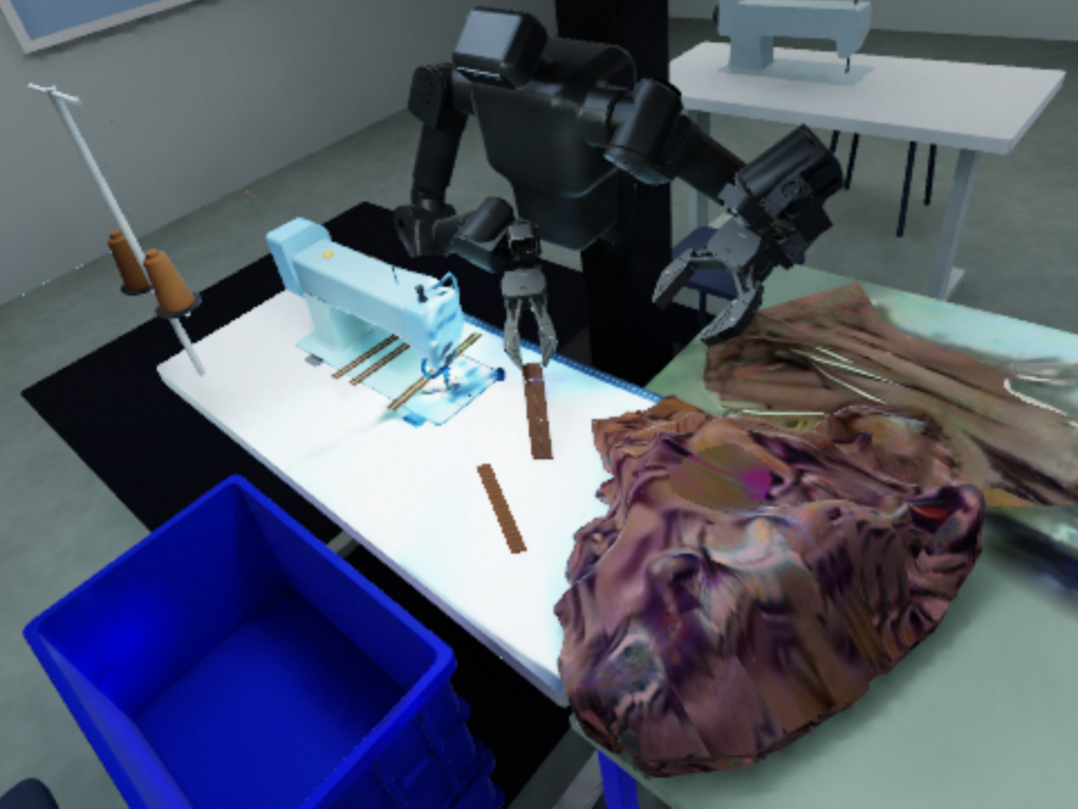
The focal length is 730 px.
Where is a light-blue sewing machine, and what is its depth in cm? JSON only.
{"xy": [348, 296], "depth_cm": 141.8}
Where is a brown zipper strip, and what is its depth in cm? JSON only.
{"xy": [534, 388], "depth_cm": 125.3}
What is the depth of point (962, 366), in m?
1.299
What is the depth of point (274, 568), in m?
1.565
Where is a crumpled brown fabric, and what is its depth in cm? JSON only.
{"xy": [951, 529], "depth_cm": 93.3}
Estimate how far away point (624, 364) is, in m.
1.843
